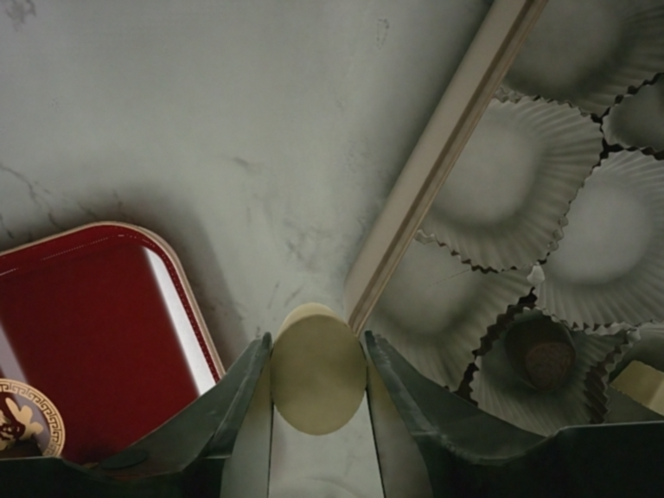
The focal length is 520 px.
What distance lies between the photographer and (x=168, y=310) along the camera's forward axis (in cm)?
24.4

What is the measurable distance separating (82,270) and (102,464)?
0.19 m

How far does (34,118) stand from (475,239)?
200mm

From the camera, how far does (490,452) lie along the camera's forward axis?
6.3cm

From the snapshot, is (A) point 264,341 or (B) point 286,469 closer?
(A) point 264,341

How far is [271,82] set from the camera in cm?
22.1

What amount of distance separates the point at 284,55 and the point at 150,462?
0.18 m

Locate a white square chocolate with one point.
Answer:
[652, 380]

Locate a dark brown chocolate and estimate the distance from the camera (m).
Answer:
[539,347], 0.231 m

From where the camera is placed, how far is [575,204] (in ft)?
0.76

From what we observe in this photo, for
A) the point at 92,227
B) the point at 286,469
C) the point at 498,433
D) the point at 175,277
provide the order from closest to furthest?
the point at 498,433, the point at 92,227, the point at 175,277, the point at 286,469

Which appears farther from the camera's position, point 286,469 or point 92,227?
point 286,469

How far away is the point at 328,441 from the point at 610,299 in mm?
153

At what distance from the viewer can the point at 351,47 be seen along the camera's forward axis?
217mm

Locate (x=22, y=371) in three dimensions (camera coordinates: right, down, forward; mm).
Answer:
(-151, 60, 252)

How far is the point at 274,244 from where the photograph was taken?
9.44 inches

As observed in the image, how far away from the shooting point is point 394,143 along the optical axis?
22.8cm

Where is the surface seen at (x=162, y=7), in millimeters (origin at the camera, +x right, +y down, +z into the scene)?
(-70, -99, 213)

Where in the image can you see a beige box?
[479,76]

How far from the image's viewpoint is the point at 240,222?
0.777 feet
